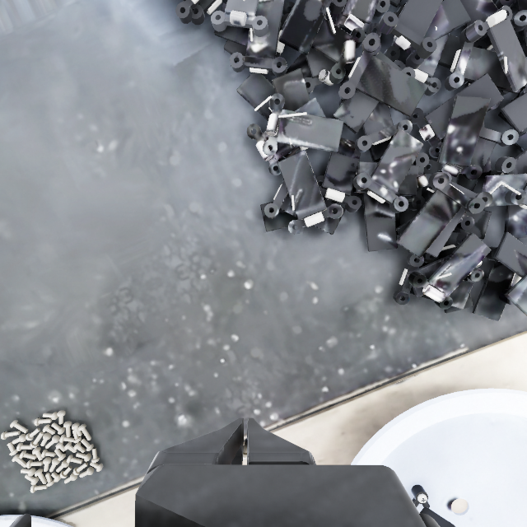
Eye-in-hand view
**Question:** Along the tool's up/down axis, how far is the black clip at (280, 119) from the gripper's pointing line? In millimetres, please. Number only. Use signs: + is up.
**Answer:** +164

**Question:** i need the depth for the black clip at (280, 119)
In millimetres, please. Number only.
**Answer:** 174

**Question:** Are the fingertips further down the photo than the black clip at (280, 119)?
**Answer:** yes

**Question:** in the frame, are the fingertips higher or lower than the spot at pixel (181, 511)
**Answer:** higher

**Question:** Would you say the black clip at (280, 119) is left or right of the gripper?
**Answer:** right

